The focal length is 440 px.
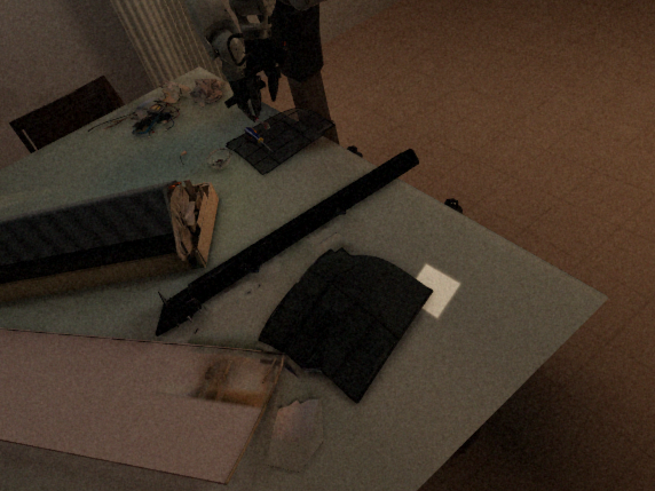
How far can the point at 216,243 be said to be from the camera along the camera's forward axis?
1220mm

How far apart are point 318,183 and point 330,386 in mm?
623

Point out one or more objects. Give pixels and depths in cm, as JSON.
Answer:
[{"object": "flat whitish scrap", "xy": [300, 445], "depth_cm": 82.3}, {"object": "long black bar", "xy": [200, 286], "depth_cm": 108.1}]

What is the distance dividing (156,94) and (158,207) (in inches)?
43.58

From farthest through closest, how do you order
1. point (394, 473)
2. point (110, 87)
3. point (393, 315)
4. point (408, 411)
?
1. point (110, 87)
2. point (393, 315)
3. point (408, 411)
4. point (394, 473)

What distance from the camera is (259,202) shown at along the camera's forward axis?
1.302 metres

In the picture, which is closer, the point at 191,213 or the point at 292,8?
the point at 191,213

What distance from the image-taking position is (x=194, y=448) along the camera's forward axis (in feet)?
2.641

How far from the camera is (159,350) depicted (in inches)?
39.82

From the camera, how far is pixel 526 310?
92.6cm

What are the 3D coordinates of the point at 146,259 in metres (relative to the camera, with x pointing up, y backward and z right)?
(-0.036, -1.132, -0.477)

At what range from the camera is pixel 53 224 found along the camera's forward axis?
1.107m

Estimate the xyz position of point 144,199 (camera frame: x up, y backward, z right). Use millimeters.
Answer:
(114, -1066, -454)

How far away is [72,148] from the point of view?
1.755 meters

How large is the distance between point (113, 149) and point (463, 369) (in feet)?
4.917

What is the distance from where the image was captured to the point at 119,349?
1.034 m

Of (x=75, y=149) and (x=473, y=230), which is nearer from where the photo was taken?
(x=473, y=230)

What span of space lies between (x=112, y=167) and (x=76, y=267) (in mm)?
579
